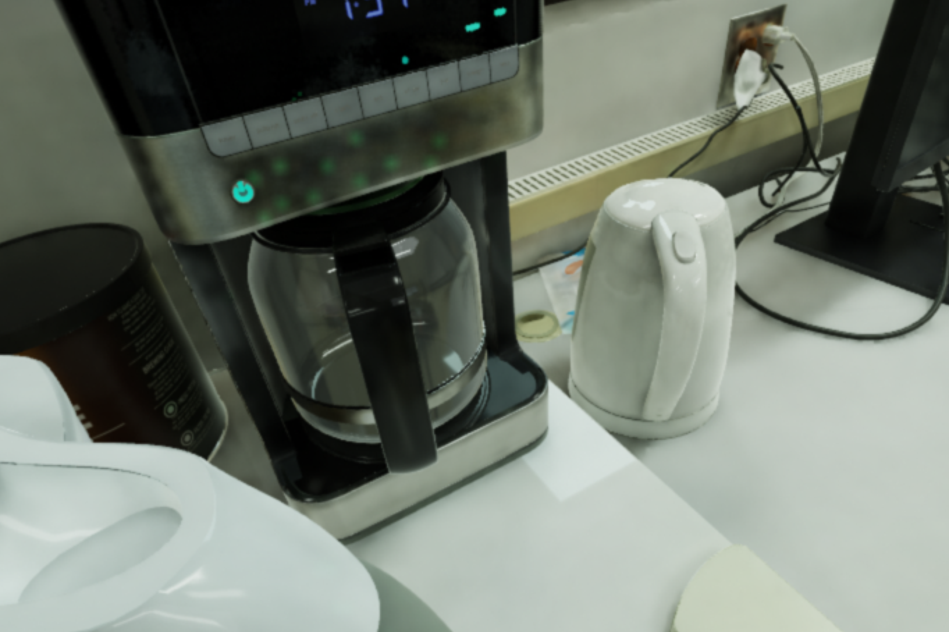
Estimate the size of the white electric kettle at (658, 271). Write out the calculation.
Real size ≈ 22.9 cm
Edge pixels: (640, 418), (670, 178)
Size in the image = √((670 − 640)² + (418 − 178)²) = 242 px
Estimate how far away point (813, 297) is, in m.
0.756
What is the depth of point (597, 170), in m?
0.801
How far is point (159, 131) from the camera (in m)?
0.219
